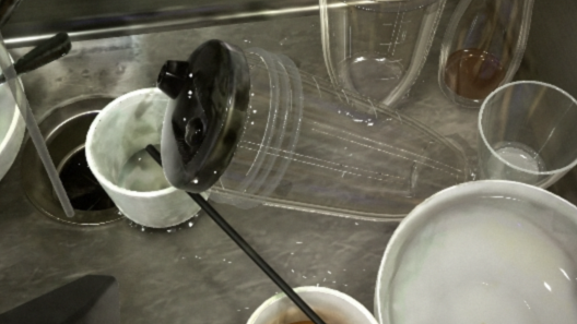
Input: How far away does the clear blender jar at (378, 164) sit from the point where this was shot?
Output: roughly 20.2 inches
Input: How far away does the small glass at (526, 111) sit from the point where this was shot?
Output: roughly 23.4 inches
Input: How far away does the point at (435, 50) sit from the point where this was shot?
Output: roughly 26.7 inches
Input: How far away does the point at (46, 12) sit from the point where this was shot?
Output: roughly 25.6 inches
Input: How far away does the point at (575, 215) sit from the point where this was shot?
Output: roughly 21.0 inches
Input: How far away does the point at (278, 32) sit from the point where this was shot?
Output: roughly 26.8 inches
